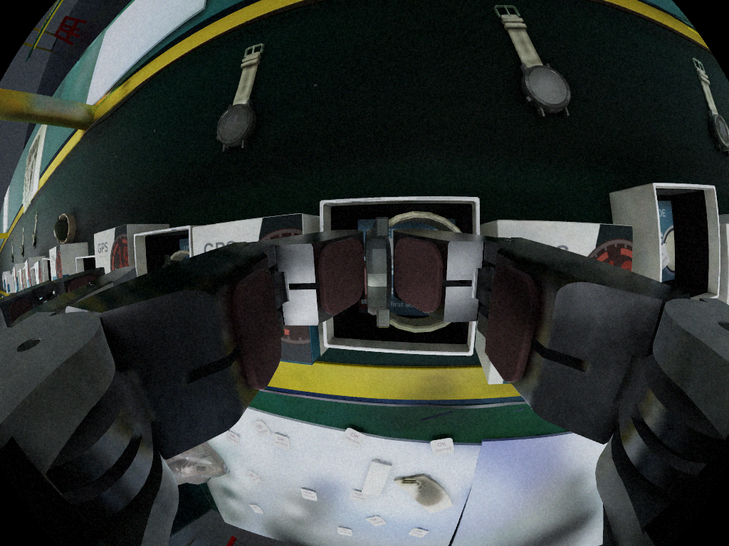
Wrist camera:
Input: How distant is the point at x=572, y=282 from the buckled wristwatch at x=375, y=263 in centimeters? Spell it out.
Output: Nine centimetres
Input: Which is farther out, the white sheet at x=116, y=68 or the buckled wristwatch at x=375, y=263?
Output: The white sheet
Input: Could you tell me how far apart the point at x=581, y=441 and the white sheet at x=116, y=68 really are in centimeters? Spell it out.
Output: Eighty-nine centimetres
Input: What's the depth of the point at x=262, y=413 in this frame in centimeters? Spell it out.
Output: Twenty-seven centimetres
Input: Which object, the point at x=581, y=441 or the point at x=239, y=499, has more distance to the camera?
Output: The point at x=239, y=499
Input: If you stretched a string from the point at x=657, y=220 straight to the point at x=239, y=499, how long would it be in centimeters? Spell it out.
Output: Fifty-nine centimetres
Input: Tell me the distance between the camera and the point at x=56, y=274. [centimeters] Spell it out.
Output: Thirty centimetres
